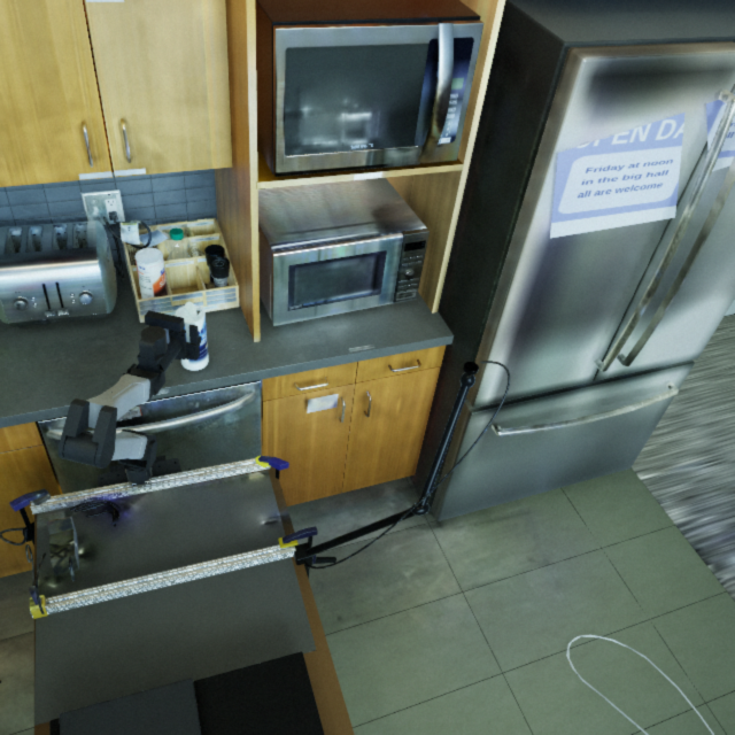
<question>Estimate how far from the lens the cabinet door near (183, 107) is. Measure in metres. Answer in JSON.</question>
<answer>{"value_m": 1.68}</answer>
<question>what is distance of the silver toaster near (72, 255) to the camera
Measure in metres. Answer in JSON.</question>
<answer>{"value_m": 1.91}</answer>
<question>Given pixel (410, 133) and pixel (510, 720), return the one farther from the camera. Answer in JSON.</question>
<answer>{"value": "pixel (510, 720)"}</answer>
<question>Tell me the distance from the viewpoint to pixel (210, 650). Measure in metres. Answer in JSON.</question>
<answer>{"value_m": 1.45}</answer>
